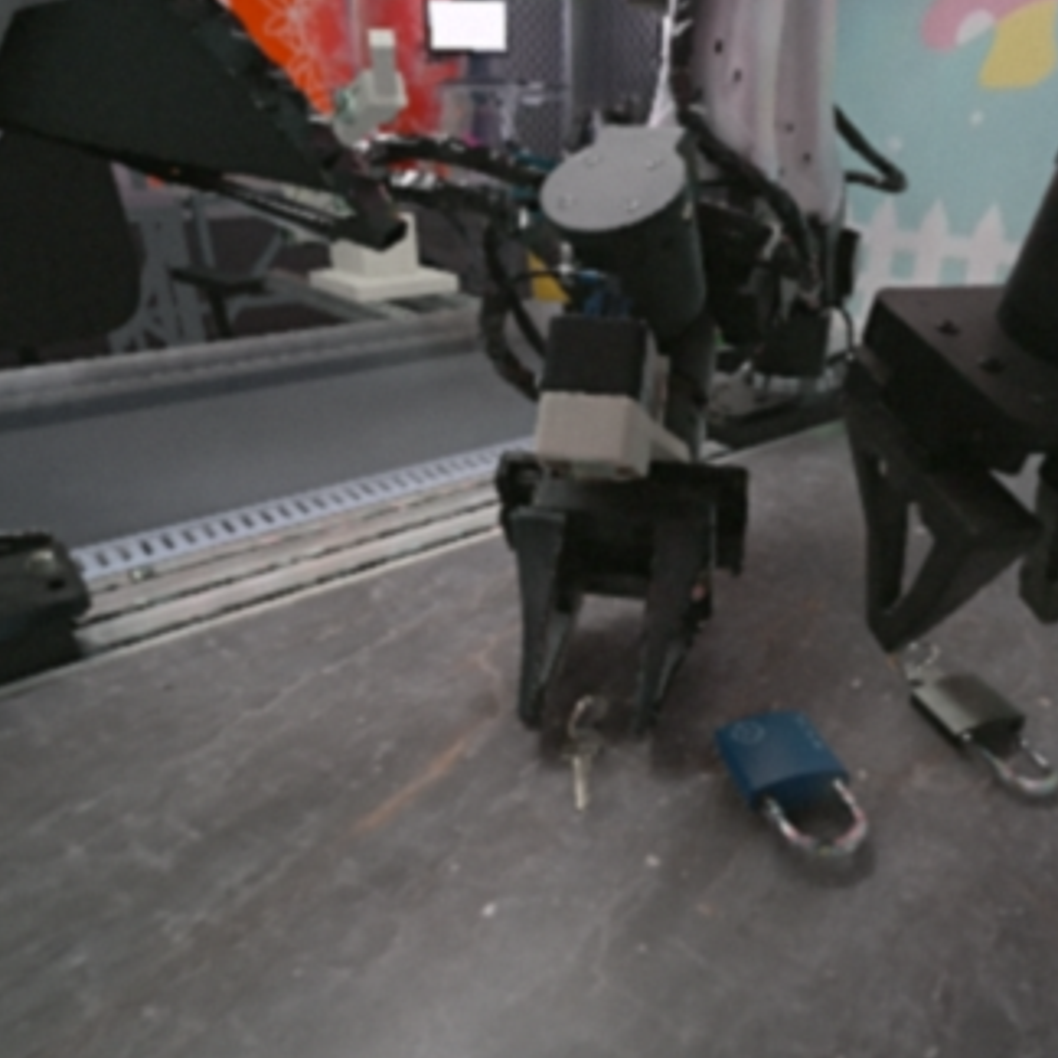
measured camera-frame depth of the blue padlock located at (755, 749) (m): 0.296
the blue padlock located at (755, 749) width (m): 0.037
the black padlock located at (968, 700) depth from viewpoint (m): 0.327
